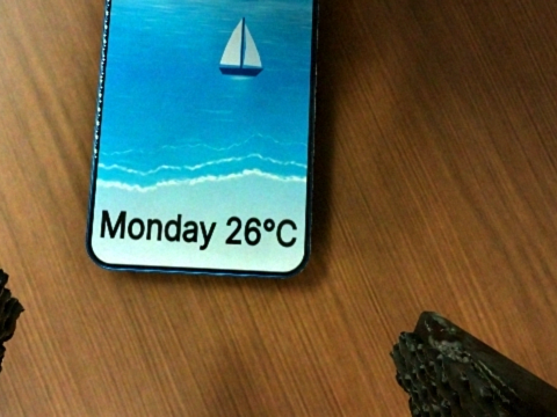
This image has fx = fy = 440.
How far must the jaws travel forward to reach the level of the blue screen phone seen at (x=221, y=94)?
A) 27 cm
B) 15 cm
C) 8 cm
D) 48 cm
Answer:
C)
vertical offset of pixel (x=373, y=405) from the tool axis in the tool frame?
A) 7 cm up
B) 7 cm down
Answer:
B)
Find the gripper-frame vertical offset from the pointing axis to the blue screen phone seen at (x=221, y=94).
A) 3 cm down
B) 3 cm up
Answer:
B)
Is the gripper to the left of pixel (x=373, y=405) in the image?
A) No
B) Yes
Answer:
B)
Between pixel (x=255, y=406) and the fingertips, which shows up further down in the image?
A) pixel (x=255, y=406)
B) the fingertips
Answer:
A)
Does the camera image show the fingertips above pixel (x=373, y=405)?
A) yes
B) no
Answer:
A)
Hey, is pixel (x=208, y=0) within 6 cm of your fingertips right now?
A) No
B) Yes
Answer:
A)
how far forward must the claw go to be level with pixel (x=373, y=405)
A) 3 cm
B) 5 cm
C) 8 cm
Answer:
A)
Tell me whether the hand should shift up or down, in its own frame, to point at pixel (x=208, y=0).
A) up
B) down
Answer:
A)
